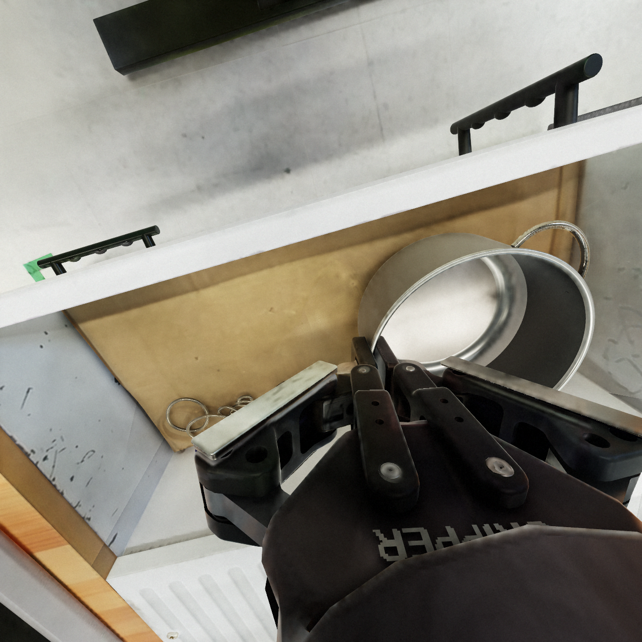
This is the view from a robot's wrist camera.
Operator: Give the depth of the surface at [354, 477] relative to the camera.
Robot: 76 millimeters
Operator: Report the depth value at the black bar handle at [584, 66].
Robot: 209 millimeters
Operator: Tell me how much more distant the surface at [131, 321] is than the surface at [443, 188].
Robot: 84 millimeters
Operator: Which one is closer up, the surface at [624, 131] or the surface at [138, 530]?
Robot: the surface at [624, 131]
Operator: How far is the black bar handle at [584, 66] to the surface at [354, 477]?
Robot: 311 millimeters
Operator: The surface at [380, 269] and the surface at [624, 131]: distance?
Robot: 111 millimeters
